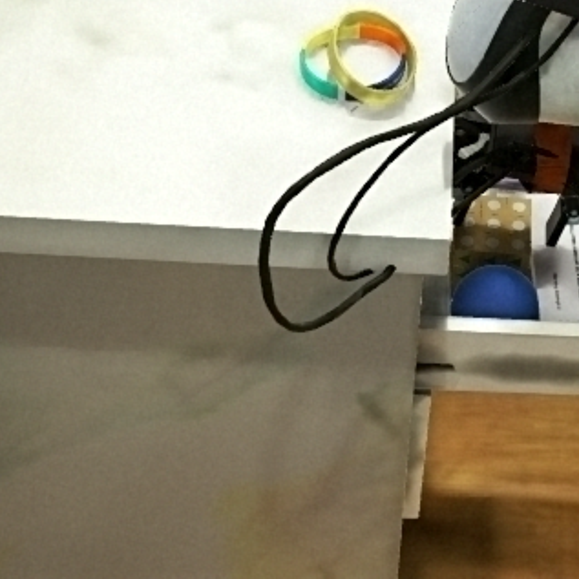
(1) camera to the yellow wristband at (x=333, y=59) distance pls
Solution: about 4.4 feet
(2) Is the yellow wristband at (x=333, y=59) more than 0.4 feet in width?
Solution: no
